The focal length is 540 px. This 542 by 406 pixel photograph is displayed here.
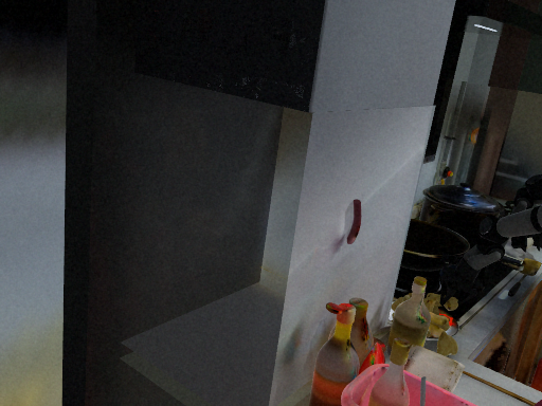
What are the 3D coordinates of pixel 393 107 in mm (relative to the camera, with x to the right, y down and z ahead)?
(242, -190, 1073)

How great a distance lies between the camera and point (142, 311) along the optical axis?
1.294 m

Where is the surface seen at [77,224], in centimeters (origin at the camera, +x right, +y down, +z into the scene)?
(-40.3, 4.5, 113.0)

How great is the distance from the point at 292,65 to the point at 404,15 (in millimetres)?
295

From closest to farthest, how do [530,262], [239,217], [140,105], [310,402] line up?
[310,402] < [140,105] < [239,217] < [530,262]

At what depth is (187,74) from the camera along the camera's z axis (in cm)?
99.0

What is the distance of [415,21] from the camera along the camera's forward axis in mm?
1043

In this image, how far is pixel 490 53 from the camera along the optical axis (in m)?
2.504

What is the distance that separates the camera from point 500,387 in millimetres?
1277

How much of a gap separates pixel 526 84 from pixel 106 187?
83.72 inches

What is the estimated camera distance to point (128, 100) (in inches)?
42.88

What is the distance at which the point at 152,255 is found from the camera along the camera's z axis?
126.8 centimetres

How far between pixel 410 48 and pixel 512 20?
0.582 m

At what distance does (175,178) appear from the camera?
125.3 cm

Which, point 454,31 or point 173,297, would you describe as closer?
point 173,297

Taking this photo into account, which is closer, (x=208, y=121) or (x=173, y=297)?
(x=208, y=121)

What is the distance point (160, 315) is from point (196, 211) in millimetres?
274
